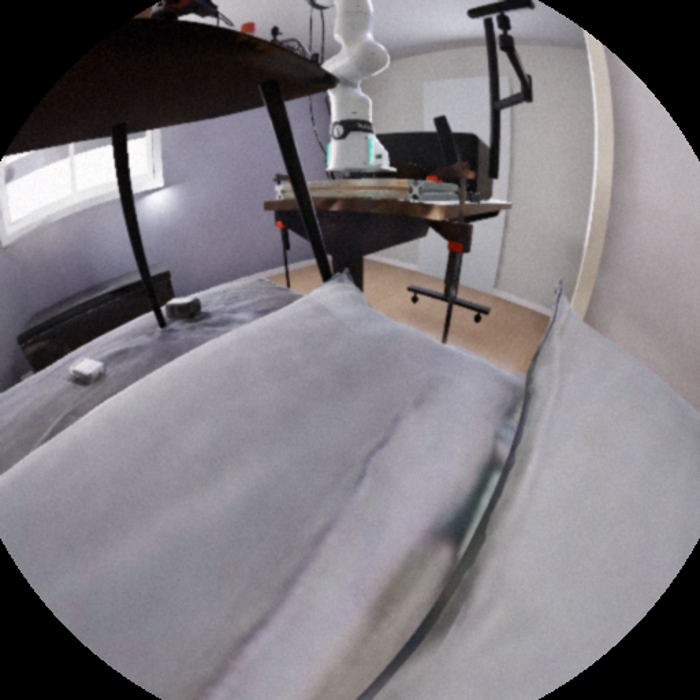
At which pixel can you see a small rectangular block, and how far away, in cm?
(175, 304), 60.9 cm

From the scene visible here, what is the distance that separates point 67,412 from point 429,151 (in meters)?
1.19

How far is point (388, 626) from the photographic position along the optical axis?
7.7 cm

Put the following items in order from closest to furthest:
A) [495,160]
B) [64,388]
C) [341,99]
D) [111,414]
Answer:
[111,414]
[64,388]
[341,99]
[495,160]

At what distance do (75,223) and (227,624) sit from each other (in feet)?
8.21

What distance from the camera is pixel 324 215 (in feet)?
2.36

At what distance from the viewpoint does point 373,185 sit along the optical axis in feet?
1.85

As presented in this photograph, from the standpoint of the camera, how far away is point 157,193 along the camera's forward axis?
1550 millimetres

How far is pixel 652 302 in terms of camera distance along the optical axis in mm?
640

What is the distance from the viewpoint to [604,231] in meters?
0.69

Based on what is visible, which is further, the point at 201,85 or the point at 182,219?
the point at 182,219

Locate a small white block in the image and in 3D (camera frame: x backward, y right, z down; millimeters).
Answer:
[88,369], at (-387, -550, 42)

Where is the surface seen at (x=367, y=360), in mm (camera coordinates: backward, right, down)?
(-248, 15, 9)

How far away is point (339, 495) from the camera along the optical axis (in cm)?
13.1

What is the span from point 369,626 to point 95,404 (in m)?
0.55

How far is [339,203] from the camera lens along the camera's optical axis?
2.092 feet

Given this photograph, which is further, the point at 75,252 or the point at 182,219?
the point at 182,219

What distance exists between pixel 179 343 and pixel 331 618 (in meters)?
0.59

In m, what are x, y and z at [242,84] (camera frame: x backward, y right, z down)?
(-0.264, -0.171, -0.424)
